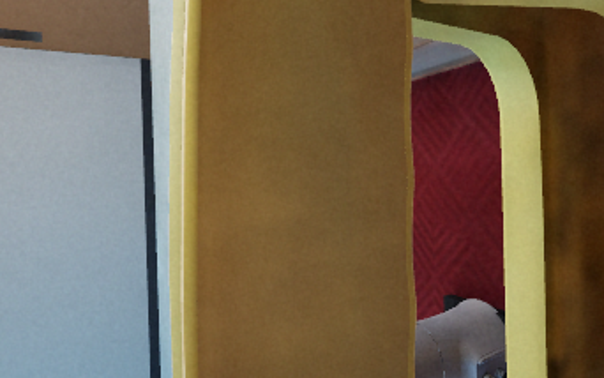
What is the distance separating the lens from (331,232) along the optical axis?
66 mm

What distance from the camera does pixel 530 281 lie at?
0.125 m

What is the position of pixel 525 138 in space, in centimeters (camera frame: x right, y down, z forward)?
(6.4, -1.4, 12.4)

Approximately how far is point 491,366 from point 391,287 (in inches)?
29.10

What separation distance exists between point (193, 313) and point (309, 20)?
4.4 cm

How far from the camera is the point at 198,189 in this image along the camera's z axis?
60mm

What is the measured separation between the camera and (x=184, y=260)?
61mm

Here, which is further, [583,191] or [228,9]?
[583,191]

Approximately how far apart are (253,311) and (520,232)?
9.5cm

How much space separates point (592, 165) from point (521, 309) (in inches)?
2.97

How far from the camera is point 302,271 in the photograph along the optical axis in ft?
0.212

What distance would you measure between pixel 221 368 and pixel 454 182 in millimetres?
838

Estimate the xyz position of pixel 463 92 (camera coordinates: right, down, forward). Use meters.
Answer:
(0.301, -0.179, 0.811)

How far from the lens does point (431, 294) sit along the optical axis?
916 mm

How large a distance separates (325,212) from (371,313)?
0.056ft

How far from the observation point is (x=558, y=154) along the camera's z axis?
0.490 ft

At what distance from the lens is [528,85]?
0.120 m

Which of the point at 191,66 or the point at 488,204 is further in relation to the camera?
the point at 488,204

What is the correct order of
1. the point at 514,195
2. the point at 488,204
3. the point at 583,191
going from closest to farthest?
the point at 514,195 → the point at 583,191 → the point at 488,204

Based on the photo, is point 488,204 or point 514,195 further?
point 488,204

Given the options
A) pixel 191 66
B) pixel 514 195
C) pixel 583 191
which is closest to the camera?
pixel 191 66

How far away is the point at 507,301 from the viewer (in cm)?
13.1

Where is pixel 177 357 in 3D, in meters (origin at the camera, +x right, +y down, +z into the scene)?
(-0.019, 0.026, 0.069)
